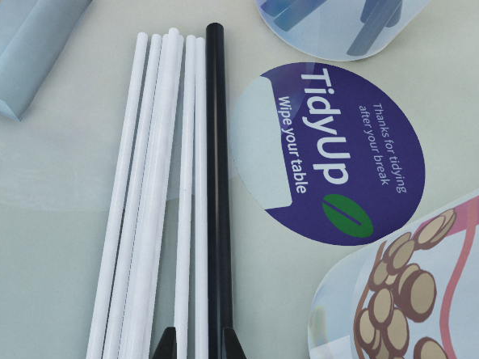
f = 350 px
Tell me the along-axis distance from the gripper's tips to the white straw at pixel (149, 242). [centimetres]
Approximately 4.6 centimetres
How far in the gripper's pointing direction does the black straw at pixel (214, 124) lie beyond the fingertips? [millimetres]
Approximately 100 millimetres
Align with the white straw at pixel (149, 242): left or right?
Left
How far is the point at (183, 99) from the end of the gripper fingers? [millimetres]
Approximately 127 millimetres
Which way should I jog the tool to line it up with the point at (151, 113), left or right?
Left
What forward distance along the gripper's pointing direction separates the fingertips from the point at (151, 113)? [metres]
Approximately 0.108 metres
